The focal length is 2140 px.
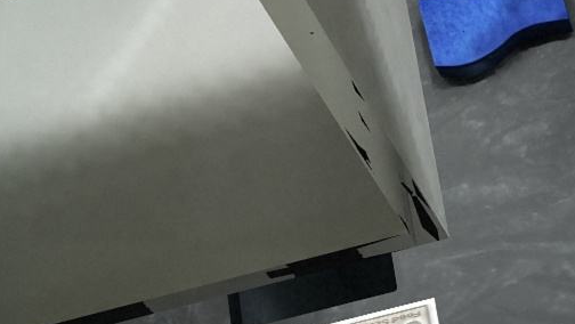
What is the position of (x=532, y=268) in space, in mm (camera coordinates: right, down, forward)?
(186, 81, 1624)

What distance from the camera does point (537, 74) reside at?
1.696 metres

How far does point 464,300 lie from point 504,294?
31 millimetres

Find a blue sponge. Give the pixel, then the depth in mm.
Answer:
[515,14], 1702 mm

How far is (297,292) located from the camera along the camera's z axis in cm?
209.0

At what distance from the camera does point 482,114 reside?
1696 millimetres

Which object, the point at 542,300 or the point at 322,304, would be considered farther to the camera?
the point at 322,304

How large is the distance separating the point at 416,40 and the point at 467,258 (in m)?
0.202

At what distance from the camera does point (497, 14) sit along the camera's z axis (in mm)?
1707

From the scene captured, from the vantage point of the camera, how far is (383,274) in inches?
91.91

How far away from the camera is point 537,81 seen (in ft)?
5.555

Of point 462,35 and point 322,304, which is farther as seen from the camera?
point 322,304

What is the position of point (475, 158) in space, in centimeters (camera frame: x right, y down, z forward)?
(14.7, -0.3, 168.1)

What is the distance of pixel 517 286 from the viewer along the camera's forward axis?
1622 millimetres

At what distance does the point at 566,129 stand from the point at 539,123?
0.023 metres

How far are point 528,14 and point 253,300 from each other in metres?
0.406

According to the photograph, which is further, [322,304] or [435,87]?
[322,304]

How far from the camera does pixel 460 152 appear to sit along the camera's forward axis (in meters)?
1.687
